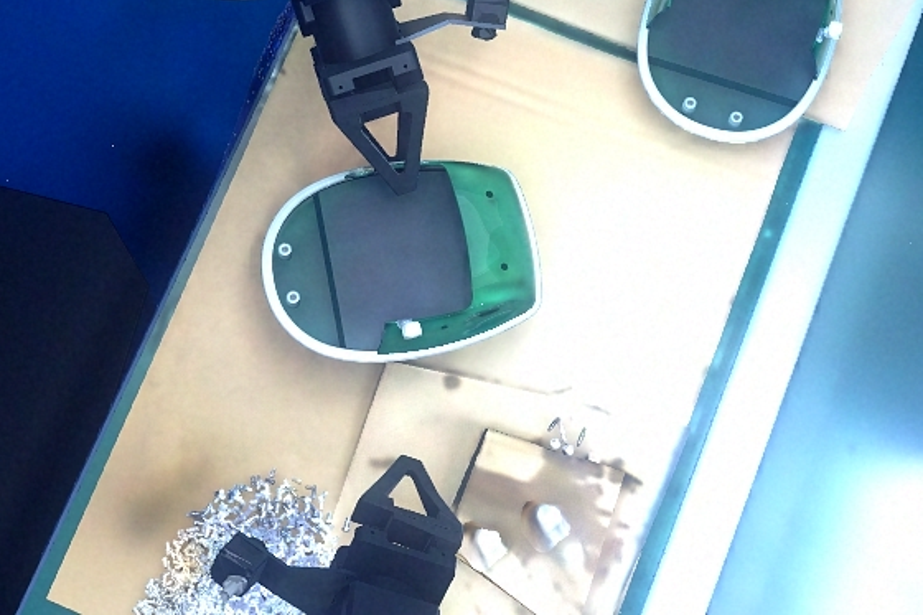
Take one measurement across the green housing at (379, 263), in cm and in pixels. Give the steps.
Actual size ~ 19.0 cm
Endpoints: (262, 280), (537, 241)
Size in pixels = sqrt((537 - 262)**2 + (280 - 241)**2) = 278 px
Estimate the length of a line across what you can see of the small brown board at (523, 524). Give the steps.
Actual size ~ 10.7 cm
Endpoints: (453, 502), (601, 549)
Size in pixels = sqrt((601 - 453)**2 + (549 - 502)**2) = 155 px
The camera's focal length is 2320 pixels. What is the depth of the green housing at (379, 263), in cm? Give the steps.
Distance = focal length * actual size / size in pixels = 2320 * 19.0 / 278 = 158.6 cm
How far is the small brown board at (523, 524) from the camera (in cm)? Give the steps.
Distance = focal length * actual size / size in pixels = 2320 * 10.7 / 155 = 160.2 cm
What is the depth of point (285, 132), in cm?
173.9
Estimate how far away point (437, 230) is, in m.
1.605
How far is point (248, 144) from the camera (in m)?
1.739
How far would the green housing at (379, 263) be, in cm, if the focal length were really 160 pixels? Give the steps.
Distance = focal length * actual size / size in pixels = 160 * 19.0 / 278 = 10.9 cm
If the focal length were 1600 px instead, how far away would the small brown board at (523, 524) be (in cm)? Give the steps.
Distance = focal length * actual size / size in pixels = 1600 * 10.7 / 155 = 110.5 cm
